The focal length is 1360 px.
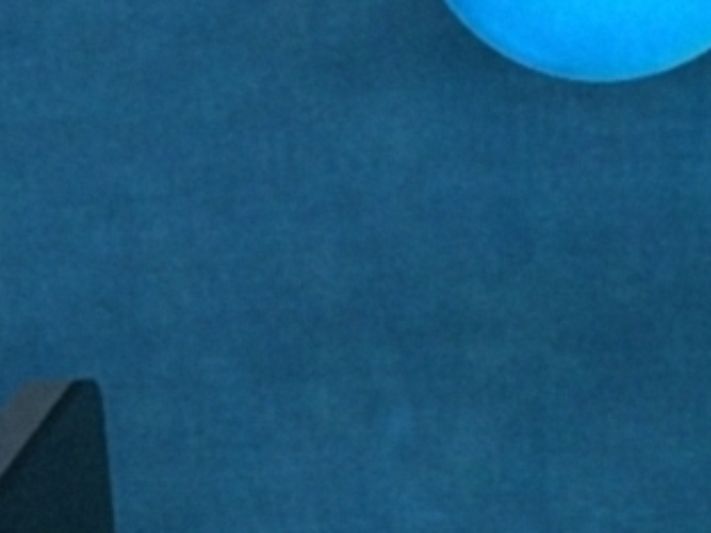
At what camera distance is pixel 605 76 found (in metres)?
0.222

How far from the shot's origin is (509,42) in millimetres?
218

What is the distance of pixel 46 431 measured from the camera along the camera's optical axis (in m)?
0.132

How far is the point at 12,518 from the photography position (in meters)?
0.122

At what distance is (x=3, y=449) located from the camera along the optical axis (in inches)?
5.07

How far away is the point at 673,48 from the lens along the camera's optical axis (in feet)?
0.698

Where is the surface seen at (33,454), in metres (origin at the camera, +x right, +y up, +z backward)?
(-0.029, -0.017, -0.127)

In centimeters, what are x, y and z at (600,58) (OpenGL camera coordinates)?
(3.9, 3.3, -21.3)

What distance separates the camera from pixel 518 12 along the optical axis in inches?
8.25

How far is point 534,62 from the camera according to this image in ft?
0.729

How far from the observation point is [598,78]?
224 mm
